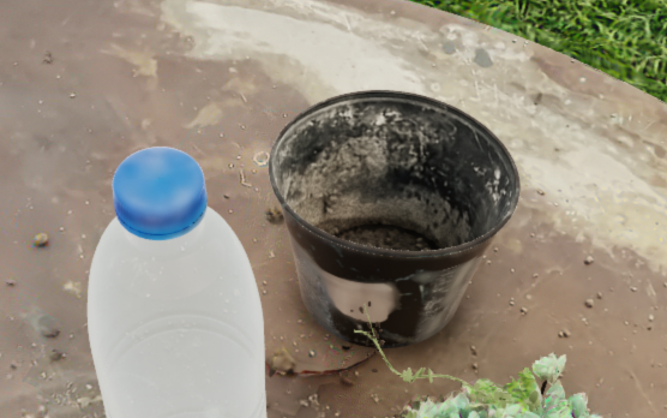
Between the point at (368,290) and the point at (574,19), the greater distance from the camera belongs to the point at (574,19).
The estimated depth of the black plastic pot seen at (382,203) from the camera is 85.8 cm.
Between the point at (36,33) and the point at (631,67), the object deeper in the scene is the point at (631,67).
Measured point to point, the point at (368,290) and the black plastic pot seen at (382,203) are 10.1 cm apart.
From the lens, the point at (427,34) is about 99.1 cm away.
